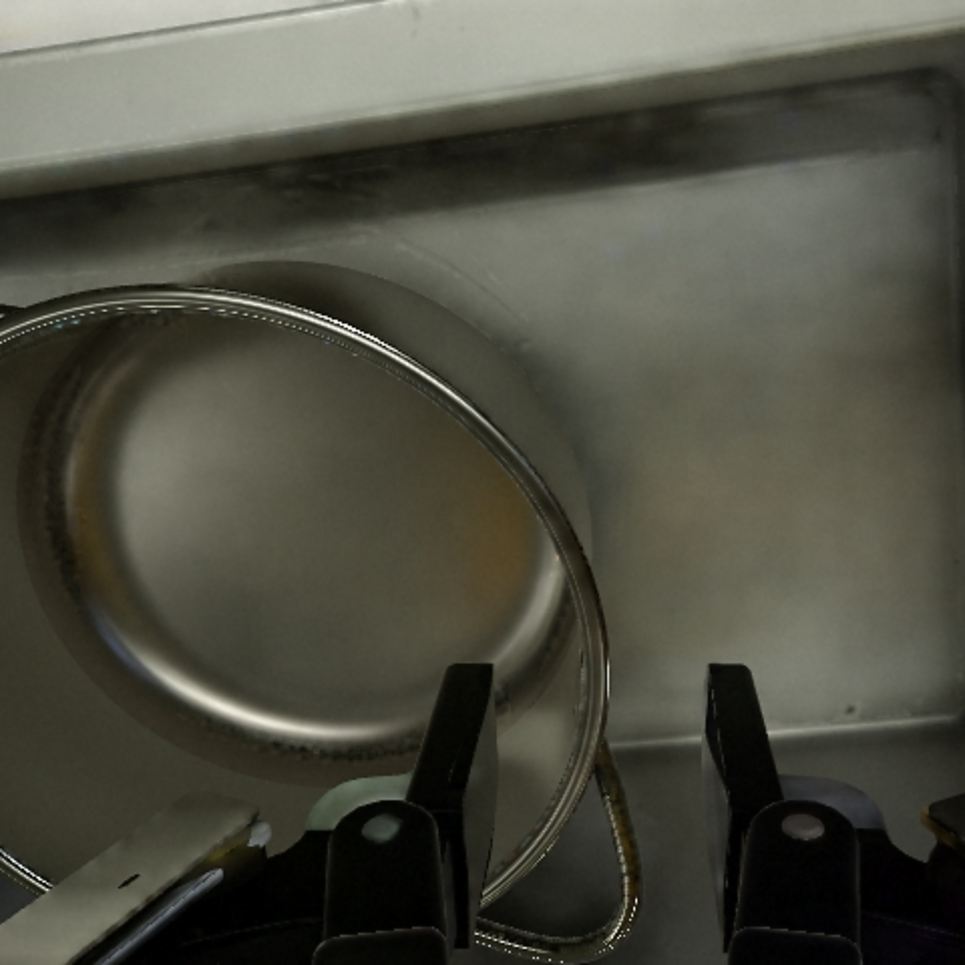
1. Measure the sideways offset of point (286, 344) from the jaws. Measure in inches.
Something like 2.6 in left.
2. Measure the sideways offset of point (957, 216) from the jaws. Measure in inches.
Something like 2.6 in right.
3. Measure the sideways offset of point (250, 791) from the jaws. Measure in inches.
Something like 3.1 in left.
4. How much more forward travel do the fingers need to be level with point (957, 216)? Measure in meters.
Close to 0.071 m.
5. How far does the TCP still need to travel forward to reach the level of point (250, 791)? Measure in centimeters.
That'd be 6.4 cm.
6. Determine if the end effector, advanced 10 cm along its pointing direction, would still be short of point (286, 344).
Nope
